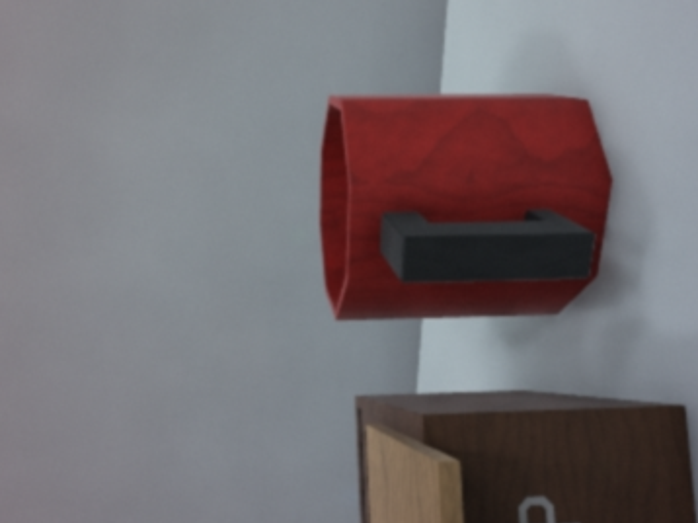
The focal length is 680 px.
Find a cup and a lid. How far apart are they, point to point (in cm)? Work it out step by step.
Cup: pixel (449, 246), depth ~ 22.0 cm
Lid: pixel (404, 500), depth ~ 20.7 cm
Offset in the image plane ~ 8.0 cm
Depth offset = 22.0 - 20.7 = 1.3 cm
Total distance = sqrt(offset in the image plane**2 + depth offset**2) = sqrt(8.0**2 + 1.3**2) = 8.1 cm
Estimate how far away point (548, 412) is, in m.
0.210
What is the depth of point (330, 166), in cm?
33.1
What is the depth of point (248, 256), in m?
0.504
